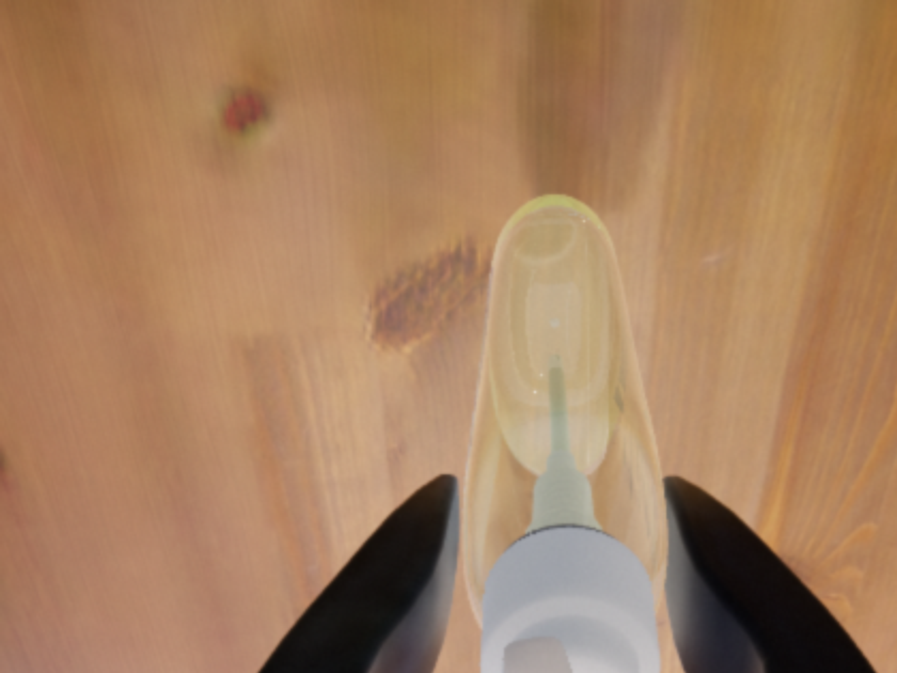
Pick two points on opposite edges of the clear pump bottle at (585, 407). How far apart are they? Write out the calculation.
Actual size ≈ 3.2 cm
Endpoints: (472, 414), (647, 404)
Size in pixels = √((647 - 472)² + (414 - 404)²) = 175 px
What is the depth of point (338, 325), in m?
0.335
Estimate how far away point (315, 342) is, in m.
0.339
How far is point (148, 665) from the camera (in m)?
0.445
